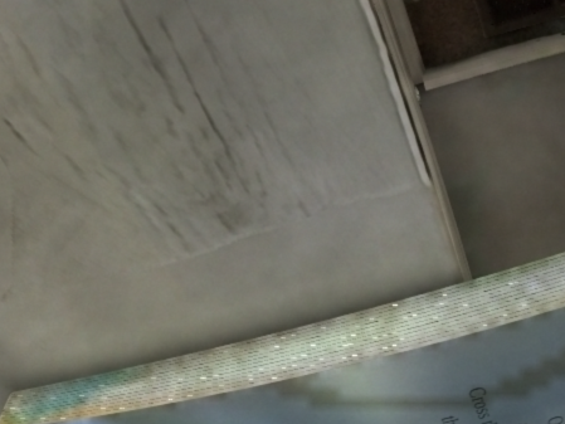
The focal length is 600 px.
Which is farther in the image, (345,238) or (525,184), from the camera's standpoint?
(525,184)

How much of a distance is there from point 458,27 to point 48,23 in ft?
3.802

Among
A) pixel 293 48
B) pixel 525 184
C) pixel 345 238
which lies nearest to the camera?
pixel 293 48

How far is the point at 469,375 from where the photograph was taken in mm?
122

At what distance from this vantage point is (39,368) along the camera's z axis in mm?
162

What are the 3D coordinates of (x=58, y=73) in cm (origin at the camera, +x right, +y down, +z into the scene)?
(-4.4, -2.7, 10.9)

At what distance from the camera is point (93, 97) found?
0.365 ft

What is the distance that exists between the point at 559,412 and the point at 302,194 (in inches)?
3.19

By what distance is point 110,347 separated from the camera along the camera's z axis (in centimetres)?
15.2

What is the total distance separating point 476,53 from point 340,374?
1.167 m

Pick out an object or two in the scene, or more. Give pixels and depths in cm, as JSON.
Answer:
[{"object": "book", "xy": [452, 393], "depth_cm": 12.5}]

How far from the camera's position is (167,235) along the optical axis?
0.422ft

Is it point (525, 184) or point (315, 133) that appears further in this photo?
point (525, 184)

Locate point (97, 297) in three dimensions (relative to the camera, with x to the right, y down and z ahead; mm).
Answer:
(-46, 21, 142)

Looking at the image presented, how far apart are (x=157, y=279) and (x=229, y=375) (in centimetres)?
2.8

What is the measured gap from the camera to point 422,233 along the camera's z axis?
12.1 centimetres

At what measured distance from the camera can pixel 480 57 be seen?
1.148m

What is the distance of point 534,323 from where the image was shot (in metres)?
0.111
